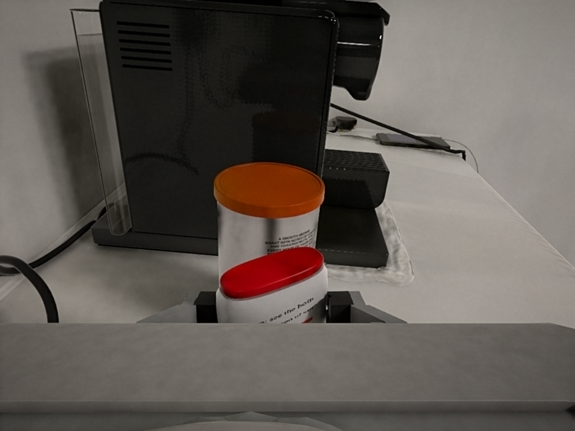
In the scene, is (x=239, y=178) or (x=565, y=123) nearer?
(x=239, y=178)

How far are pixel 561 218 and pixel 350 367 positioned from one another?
1118 millimetres

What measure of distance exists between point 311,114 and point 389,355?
0.845ft

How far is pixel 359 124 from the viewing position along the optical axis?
89.9 centimetres

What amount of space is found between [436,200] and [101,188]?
0.475 metres

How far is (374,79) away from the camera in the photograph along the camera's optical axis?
13.17 inches

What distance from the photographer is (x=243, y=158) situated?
348 millimetres

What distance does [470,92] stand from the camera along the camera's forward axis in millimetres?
847

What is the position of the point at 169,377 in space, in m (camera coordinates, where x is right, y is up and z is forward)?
(-0.029, -0.040, 0.092)

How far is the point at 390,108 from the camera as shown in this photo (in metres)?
0.876

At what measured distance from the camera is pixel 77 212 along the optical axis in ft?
1.432

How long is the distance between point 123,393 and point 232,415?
0.123ft

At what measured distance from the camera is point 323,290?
0.530 feet

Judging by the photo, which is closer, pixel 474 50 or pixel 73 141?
pixel 73 141

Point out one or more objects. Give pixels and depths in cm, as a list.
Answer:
- orange lid (300, 186): 25.9 cm

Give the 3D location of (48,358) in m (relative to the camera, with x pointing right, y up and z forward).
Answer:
(-0.063, -0.038, 0.100)

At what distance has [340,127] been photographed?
2.843 feet

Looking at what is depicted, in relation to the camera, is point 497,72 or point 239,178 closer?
point 239,178
